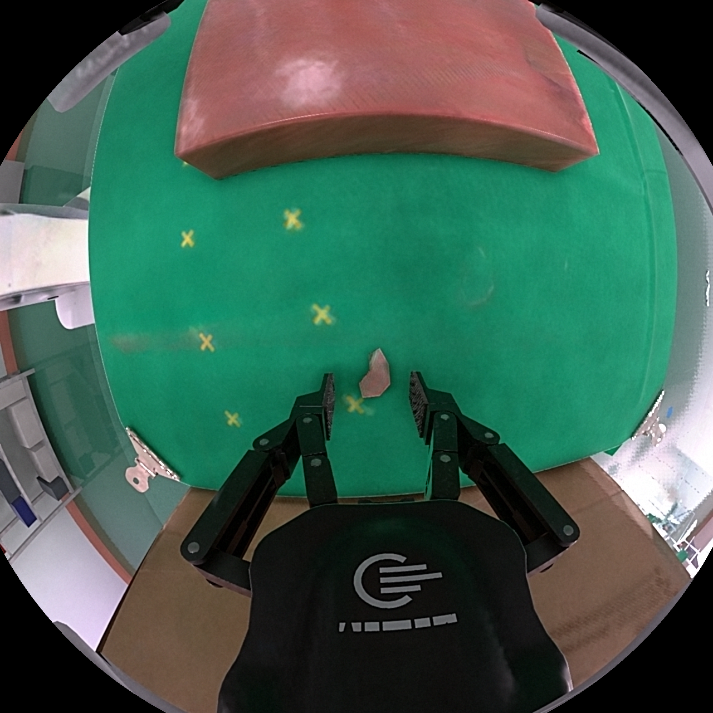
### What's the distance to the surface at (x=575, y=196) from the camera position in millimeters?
141 mm

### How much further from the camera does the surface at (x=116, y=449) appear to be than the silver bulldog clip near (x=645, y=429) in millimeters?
919 mm

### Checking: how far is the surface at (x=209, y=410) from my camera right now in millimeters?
191 mm

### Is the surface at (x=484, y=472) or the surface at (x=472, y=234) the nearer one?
the surface at (x=484, y=472)

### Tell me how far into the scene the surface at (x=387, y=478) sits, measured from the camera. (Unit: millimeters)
206 mm

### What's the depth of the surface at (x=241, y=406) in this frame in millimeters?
190 mm

